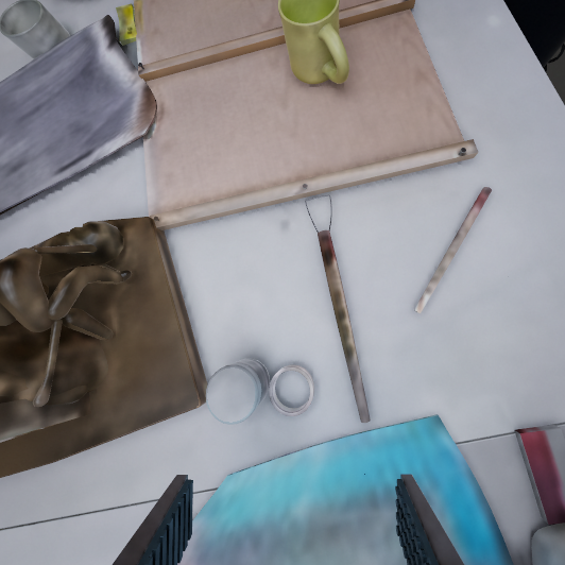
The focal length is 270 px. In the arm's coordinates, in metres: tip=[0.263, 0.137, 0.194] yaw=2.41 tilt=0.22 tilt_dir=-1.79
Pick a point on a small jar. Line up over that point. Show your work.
Small jar: pixel (235, 398)
Going straight down, the gripper lands at: (323, 377)
Gap right in the image ≈ -0.089 m
Gap up in the image ≈ -0.010 m
Image right, in the arm's axes = (cos(yaw), sin(yaw)) = (cos(2.41), sin(2.41)) = (-0.744, 0.668)
Image up, in the arm's axes = (-sin(yaw), cos(yaw)) = (-0.668, -0.744)
Move = gap right × image right + gap up × image up = -0.089 × (-0.744, 0.668) + (-0.010) × (-0.668, -0.744) = (0.073, -0.052) m
Goal = tip + move = (0.263, 0.137) + (0.073, -0.052) = (0.336, 0.085) m
Distance to move = √(0.073² + (-0.052)²) = 0.090 m
Lined up to begin with (within 0.02 m)? 0.090 ≥ 0.02, so no
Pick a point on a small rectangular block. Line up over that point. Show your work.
Small rectangular block: pixel (562, 483)
Going straight down, the gripper lands at: (323, 377)
Gap right in the image ≈ 0.241 m
Gap up in the image ≈ -0.092 m
Image right, in the arm's axes = (cos(yaw), sin(yaw)) = (cos(2.41), sin(2.41)) = (-0.744, 0.668)
Image up, in the arm's axes = (-sin(yaw), cos(yaw)) = (-0.668, -0.744)
Move = gap right × image right + gap up × image up = 0.241 × (-0.744, 0.668) + (-0.092) × (-0.668, -0.744) = (-0.118, 0.229) m
Goal = tip + move = (0.263, 0.137) + (-0.118, 0.229) = (0.145, 0.366) m
Distance to move = √((-0.118)² + 0.229²) = 0.258 m
Lined up to begin with (within 0.02 m)? 0.258 ≥ 0.02, so no
